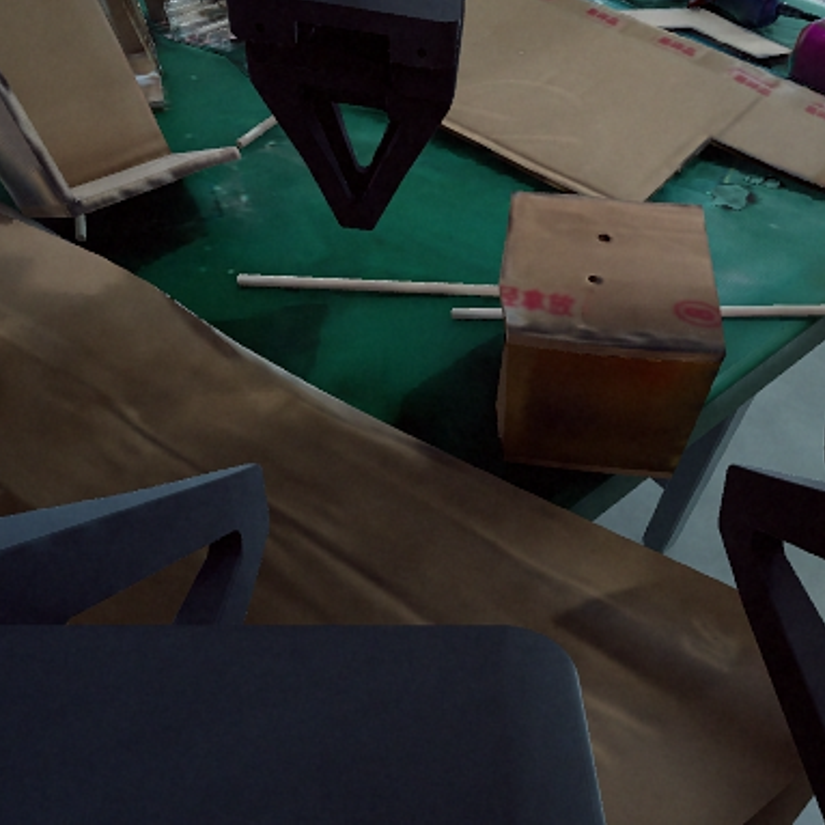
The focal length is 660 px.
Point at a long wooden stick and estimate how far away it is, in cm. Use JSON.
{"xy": [382, 285], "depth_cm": 31.4}
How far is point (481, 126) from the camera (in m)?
0.401
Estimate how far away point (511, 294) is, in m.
0.210
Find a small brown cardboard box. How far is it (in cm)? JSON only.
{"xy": [625, 319], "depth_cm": 20.4}
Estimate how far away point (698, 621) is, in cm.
17.9
